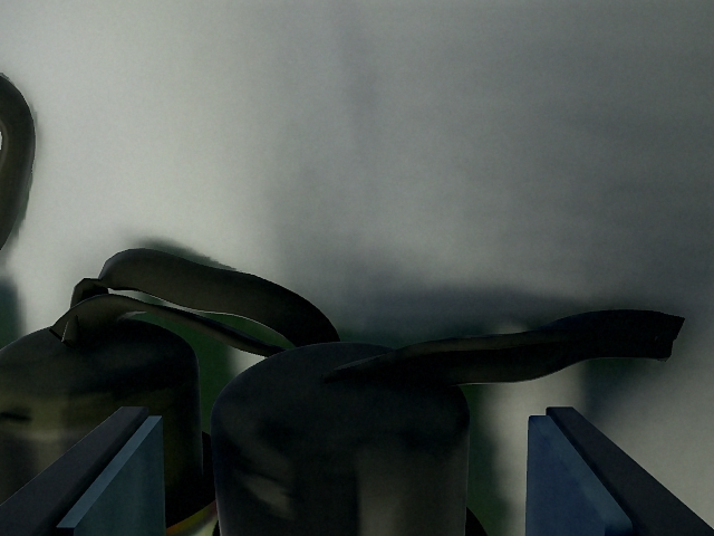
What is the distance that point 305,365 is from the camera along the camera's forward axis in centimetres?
13.9

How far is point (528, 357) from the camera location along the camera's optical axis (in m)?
0.133

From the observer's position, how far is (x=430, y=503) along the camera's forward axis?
123 millimetres

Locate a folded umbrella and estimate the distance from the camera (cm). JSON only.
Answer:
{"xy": [351, 401], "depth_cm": 12.8}

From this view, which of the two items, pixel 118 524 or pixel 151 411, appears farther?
pixel 151 411

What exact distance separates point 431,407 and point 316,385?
0.064 ft

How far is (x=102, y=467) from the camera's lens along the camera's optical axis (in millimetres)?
100

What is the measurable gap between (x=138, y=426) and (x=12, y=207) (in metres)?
0.084

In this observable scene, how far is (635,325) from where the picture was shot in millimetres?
133

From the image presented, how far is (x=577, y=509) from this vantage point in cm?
9.4

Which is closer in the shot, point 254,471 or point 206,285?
point 254,471

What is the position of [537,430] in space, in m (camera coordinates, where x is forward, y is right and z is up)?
(0.115, 0.026, -0.023)

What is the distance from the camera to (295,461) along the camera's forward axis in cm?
11.8

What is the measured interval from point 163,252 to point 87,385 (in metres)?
0.034

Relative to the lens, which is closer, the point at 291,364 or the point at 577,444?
the point at 577,444

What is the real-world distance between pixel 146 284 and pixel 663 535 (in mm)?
112

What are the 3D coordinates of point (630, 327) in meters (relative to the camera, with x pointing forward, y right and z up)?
(0.132, 0.045, -0.010)

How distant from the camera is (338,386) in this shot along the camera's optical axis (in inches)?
5.19
